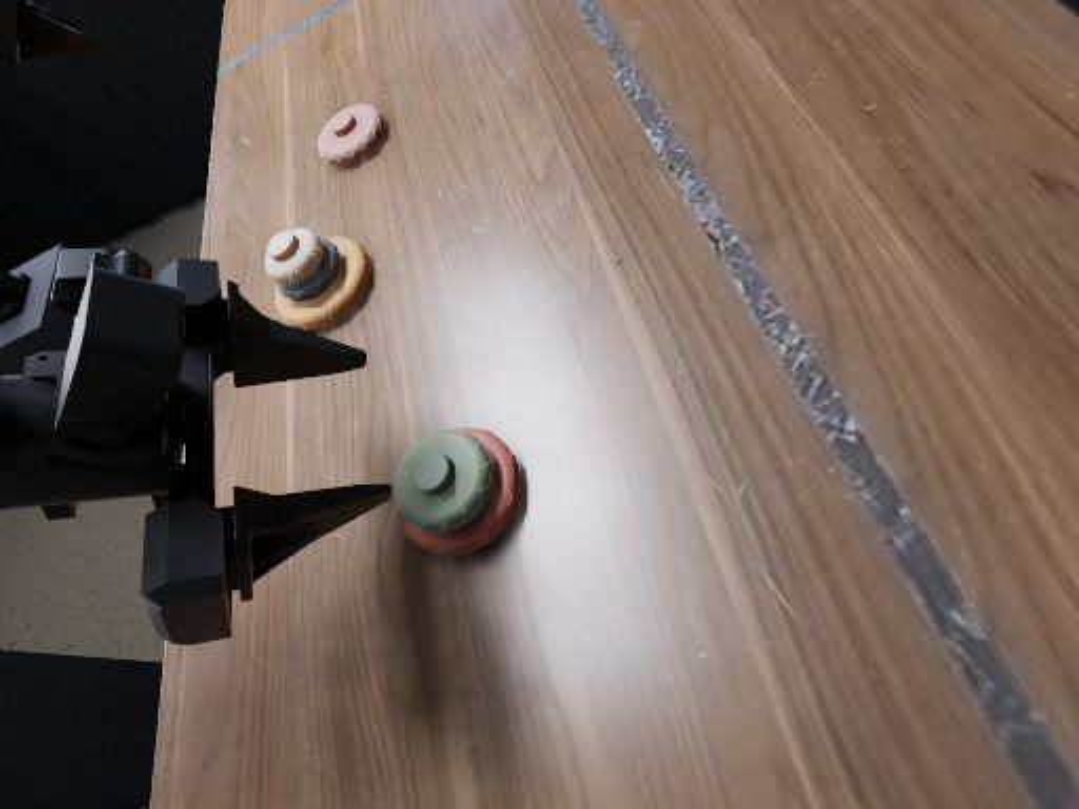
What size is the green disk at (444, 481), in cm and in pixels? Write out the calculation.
True size ~ 6.6 cm
Edge pixels: (444, 429), (444, 533)
Size in the image = 533 - 429 = 104 px
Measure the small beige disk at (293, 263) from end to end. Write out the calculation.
True size ~ 4.5 cm
Edge pixels: (293, 230), (293, 284)
Size in the image = 284 - 230 = 54 px
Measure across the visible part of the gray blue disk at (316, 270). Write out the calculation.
True size ~ 6.0 cm
Edge pixels: (288, 299), (339, 248)
Size in the image = sqrt((339 - 288)**2 + (299 - 248)**2) = 72 px
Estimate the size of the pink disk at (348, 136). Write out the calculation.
True size ~ 7.4 cm
Edge pixels: (320, 155), (381, 115)
Size in the image = sqrt((381 - 320)**2 + (155 - 115)**2) = 73 px
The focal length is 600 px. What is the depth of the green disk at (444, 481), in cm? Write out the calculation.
Distance from the camera = focal length * true size / size in the image = 600 * 6.6 / 104 = 38.1 cm
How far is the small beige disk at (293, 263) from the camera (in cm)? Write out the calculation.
Distance from the camera = focal length * true size / size in the image = 600 * 4.5 / 54 = 50.0 cm
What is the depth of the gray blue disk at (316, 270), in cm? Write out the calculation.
Distance from the camera = focal length * true size / size in the image = 600 * 6.0 / 72 = 50.0 cm
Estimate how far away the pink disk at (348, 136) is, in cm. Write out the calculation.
Distance from the camera = focal length * true size / size in the image = 600 * 7.4 / 73 = 60.8 cm
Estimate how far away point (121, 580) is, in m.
1.678
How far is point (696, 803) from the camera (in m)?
0.287
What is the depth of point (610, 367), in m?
0.407
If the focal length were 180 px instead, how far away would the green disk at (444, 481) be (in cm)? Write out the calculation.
Distance from the camera = focal length * true size / size in the image = 180 * 6.6 / 104 = 11.4 cm
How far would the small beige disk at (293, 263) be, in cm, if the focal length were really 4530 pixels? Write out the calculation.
Distance from the camera = focal length * true size / size in the image = 4530 * 4.5 / 54 = 377.5 cm
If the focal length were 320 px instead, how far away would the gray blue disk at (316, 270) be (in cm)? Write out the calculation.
Distance from the camera = focal length * true size / size in the image = 320 * 6.0 / 72 = 26.7 cm
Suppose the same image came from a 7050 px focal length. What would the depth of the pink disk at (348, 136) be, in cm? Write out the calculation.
Distance from the camera = focal length * true size / size in the image = 7050 * 7.4 / 73 = 714.7 cm
